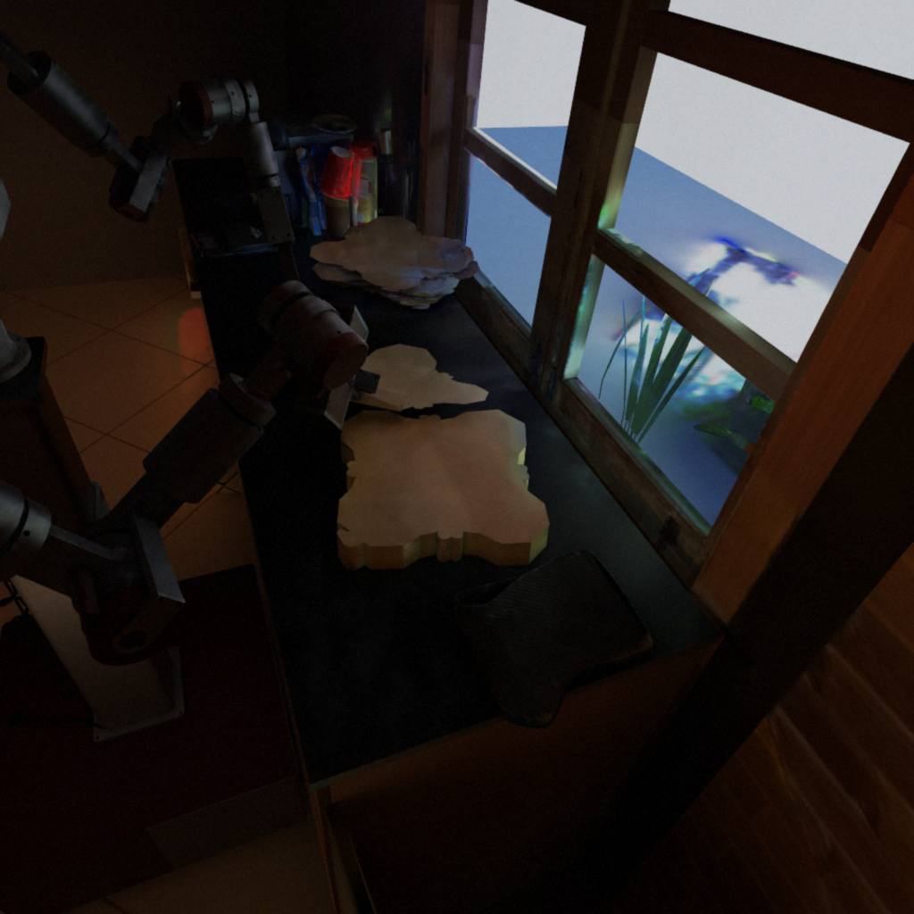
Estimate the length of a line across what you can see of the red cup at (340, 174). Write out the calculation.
Real size ≈ 11.7 cm
Edge pixels: (333, 196), (348, 149)
Apparent size = √((348 − 333)² + (196 − 149)²) = 49 px
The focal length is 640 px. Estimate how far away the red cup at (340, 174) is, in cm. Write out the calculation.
Depth = focal length × real size ÷ apparent size = 640 × 11.7 ÷ 49 = 152.8 cm
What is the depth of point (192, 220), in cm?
168.7
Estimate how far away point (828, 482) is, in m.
0.686
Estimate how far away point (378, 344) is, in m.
1.311
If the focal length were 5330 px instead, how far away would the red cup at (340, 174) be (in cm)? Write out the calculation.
Depth = focal length × real size ÷ apparent size = 5330 × 11.7 ÷ 49 = 1272.7 cm
